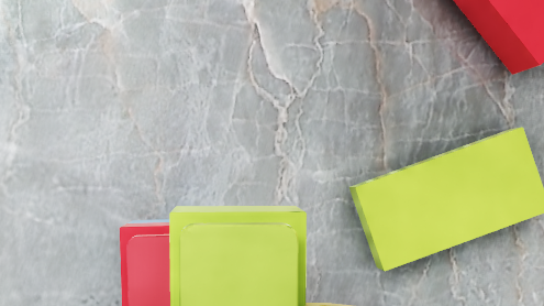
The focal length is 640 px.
Give me the range from the camera to the spot at (511, 259).

I'd say 0.246 m.

is the green toy brick at pixel (225, 283) further away than 0.2 m from cam
(yes/no)

no

Work out whether the spot at (125, 253) or the spot at (89, 165) is the more distant one.

The spot at (89, 165), it's more distant.

i need the depth for the spot at (240, 87)

It's roughly 0.237 m from the lens.

From this vantage point, how far off is the spot at (491, 273)?

Its depth is about 0.245 m.

What's the distance to the spot at (79, 73) from the camera position?

Approximately 0.230 m.

What's the camera's distance to the spot at (98, 305)?

That's 0.226 m.

If you stretched a string from the green toy brick at pixel (225, 283) straight to the spot at (491, 273), how long would it be?

Somewhere around 0.142 m.

